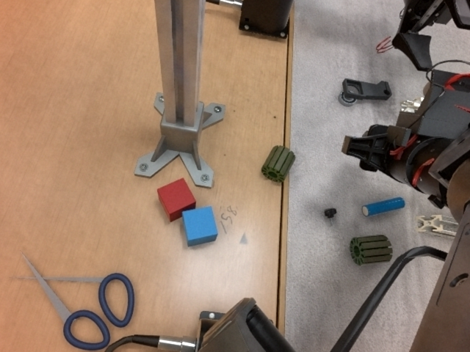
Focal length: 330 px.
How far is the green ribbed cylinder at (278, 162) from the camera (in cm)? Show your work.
Real span ≈ 5.6 cm
Edges: (270, 179), (287, 147)
Apparent span = √((287 - 270)² + (179 - 147)²) = 36 px
Distance = focal length · real span / apparent span = 330 · 5.6 / 36 = 51.3 cm
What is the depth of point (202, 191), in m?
0.505
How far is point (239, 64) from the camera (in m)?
0.616
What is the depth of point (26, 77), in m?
0.544
